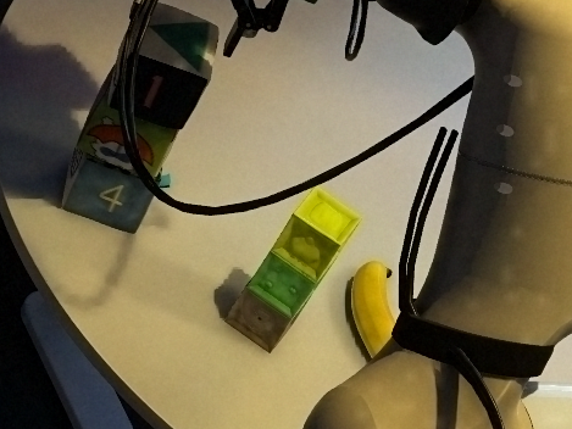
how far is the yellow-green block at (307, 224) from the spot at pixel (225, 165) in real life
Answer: 1 foot.
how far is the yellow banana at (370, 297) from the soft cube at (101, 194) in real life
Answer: 1 foot.
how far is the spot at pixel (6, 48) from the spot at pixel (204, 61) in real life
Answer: 1 foot.
